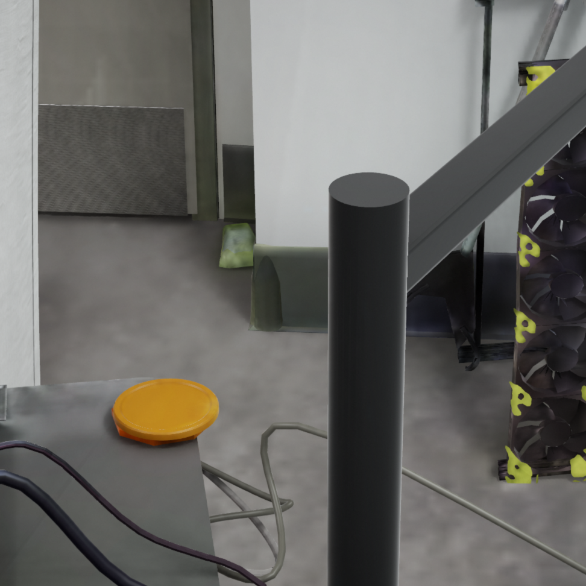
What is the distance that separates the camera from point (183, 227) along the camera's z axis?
3.30 meters

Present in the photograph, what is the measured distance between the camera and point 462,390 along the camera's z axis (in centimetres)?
279.7

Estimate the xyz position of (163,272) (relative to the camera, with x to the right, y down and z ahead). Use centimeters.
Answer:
(-22.6, -3.5, 314.4)

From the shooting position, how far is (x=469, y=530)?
2.48 meters

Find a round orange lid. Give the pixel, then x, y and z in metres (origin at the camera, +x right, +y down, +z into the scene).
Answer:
[153, 402], at (-0.091, 0.071, 1.172)

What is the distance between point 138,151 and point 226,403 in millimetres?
671

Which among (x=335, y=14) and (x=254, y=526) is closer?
(x=254, y=526)

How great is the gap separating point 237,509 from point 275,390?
31.6cm

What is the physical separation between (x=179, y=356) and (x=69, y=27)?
2.169 ft

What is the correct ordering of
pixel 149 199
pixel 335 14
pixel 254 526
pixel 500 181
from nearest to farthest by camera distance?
pixel 500 181 → pixel 254 526 → pixel 335 14 → pixel 149 199

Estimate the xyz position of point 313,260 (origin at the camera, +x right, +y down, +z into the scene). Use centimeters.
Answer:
(3.4, -5.3, 290.3)

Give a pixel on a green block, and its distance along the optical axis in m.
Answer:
[237,242], 3.166 m

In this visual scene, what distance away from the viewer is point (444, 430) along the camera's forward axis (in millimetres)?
2701

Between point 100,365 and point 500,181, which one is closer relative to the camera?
point 500,181

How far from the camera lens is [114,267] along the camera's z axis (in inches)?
124.45

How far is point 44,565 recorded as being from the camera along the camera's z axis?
1.04 meters

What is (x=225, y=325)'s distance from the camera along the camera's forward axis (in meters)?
2.98

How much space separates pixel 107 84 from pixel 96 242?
28.4 centimetres

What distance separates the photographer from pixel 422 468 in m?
2.61
